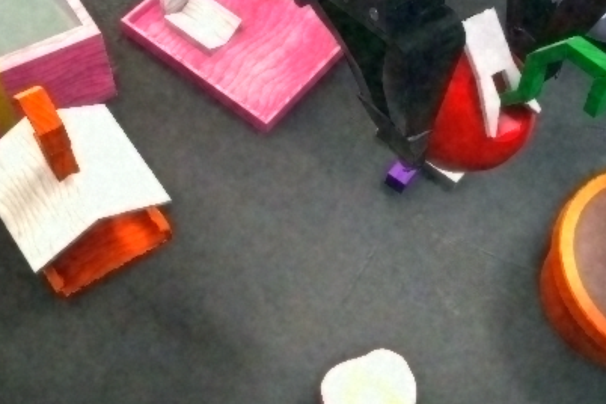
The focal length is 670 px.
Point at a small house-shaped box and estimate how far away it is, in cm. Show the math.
Location: (59, 211)
Edge pixels: (3, 223), (132, 143)
Size in the image = sqrt((132 - 3)^2 + (223 - 143)^2) = 152 px
Physical size ≈ 7.8 cm
Distance = focal length * physical size / size in the image = 670 * 7.8 / 152 = 34.4 cm
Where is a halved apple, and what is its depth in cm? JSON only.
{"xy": [386, 401], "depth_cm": 35.8}
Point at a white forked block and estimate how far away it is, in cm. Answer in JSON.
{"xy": [492, 47], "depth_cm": 22.1}
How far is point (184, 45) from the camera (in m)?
0.453
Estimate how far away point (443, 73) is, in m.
0.185
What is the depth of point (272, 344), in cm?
38.9
